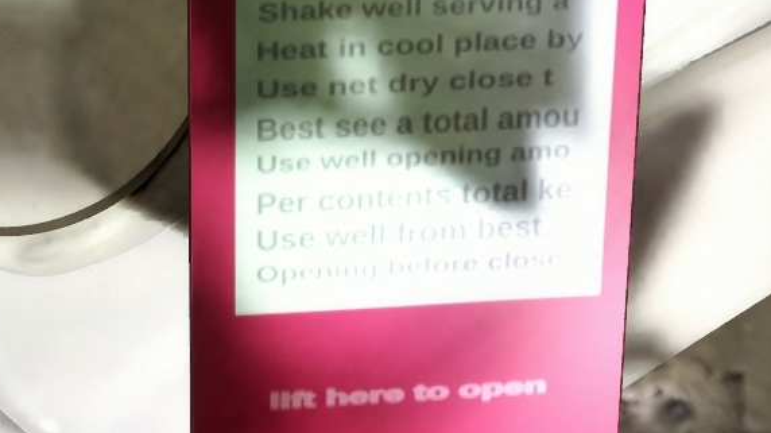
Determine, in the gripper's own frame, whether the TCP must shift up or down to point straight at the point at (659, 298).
Down.
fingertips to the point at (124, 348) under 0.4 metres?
Yes.
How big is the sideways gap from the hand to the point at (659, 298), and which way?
Right: 0.10 metres.
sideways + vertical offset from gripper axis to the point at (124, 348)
Left: 0.08 metres / down: 0.07 metres.
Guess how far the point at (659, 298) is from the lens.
Approximately 0.37 metres.
